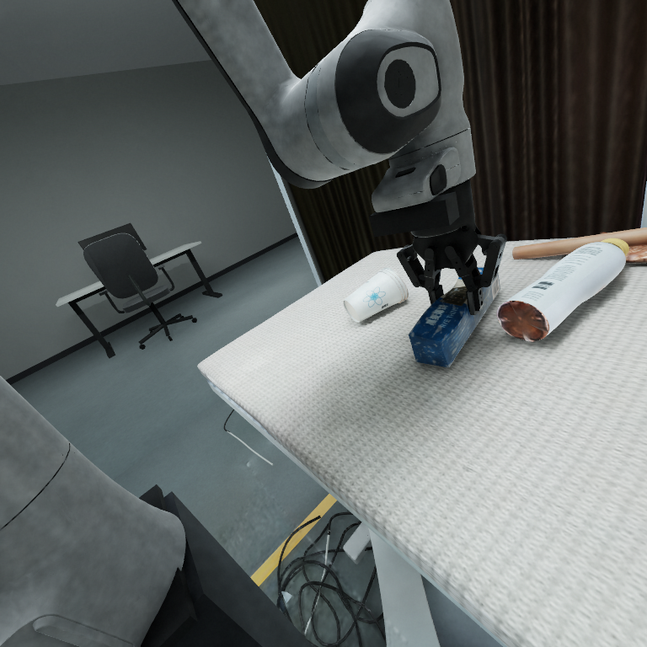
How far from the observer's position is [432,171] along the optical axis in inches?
11.40

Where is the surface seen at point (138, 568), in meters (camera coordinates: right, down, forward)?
(-0.148, 0.196, 0.242)

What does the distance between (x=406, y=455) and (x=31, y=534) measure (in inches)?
11.29

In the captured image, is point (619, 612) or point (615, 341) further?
point (615, 341)

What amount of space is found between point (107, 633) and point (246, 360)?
404mm

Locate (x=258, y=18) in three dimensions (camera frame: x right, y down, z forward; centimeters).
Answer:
(-6.1, -28.5, 28.3)

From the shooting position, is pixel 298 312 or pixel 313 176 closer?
pixel 313 176

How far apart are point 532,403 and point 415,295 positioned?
31.3 cm

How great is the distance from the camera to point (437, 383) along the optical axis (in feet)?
1.19

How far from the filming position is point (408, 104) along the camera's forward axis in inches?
9.71

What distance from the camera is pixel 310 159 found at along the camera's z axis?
0.30 m

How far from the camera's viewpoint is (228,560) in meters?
0.40

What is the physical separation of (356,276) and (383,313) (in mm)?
244

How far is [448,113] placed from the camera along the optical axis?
0.967 feet

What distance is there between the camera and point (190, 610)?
23.7 centimetres

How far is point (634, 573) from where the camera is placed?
7.03 inches

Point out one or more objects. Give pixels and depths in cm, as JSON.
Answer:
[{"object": "white paper cups", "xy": [355, 305], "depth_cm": 53.5}, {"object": "white bottle", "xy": [572, 280], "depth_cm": 36.5}]

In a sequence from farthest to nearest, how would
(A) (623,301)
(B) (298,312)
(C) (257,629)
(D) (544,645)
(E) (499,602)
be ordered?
(B) (298,312), (A) (623,301), (C) (257,629), (E) (499,602), (D) (544,645)
